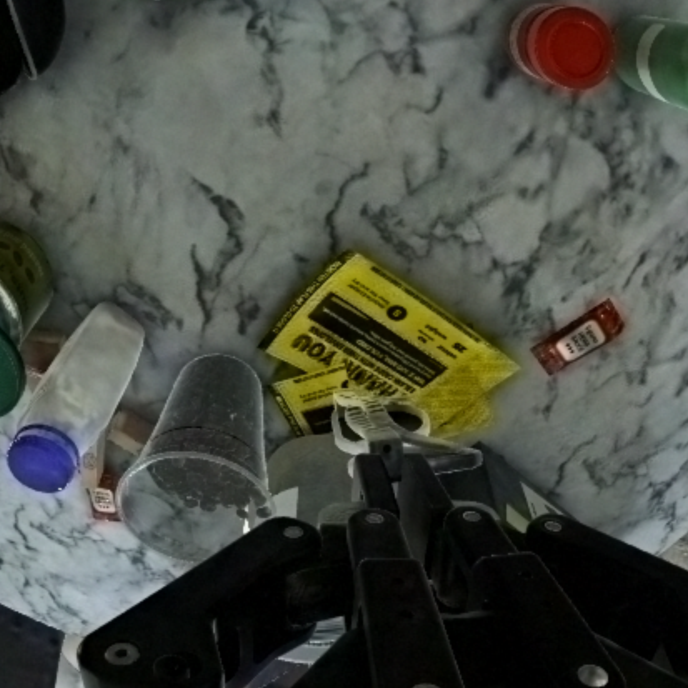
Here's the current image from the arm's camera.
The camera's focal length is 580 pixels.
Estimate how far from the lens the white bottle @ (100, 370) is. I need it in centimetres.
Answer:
Around 31.4 centimetres.
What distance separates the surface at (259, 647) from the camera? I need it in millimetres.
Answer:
I'd estimate 107 millimetres.
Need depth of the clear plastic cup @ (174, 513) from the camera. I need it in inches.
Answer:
It's about 14.2 inches away.
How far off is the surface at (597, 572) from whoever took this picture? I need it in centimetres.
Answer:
Maybe 10.8 centimetres.
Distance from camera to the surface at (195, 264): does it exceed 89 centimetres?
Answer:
No.
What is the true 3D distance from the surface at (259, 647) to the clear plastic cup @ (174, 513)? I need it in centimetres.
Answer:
Approximately 27.4 centimetres.
